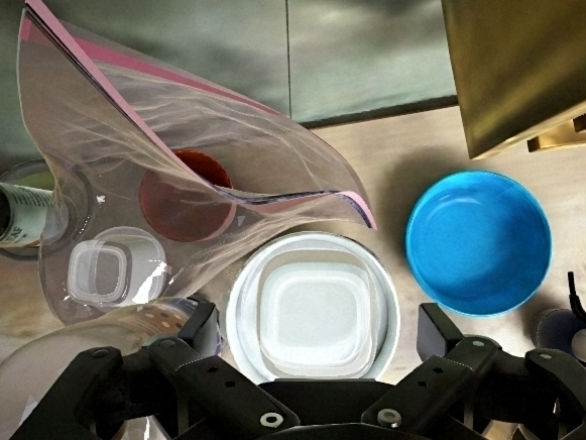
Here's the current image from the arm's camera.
Depth estimate for the blue bowl seen at (487,225), please. Give it in m.
Answer: 0.385
Of the two, the translucent plastic container seen at (301,321) and the plastic zip bag seen at (99,143), which is closest to the camera?
Answer: translucent plastic container
Estimate how far from the lens the surface at (190,433) is. Give it in m.
Answer: 0.102
Depth-wise, which is further back, the surface at (8,143) or the surface at (504,247)?
Answer: surface at (504,247)
please estimate depth for the surface at (399,72)
Give it in m.
Answer: 0.332
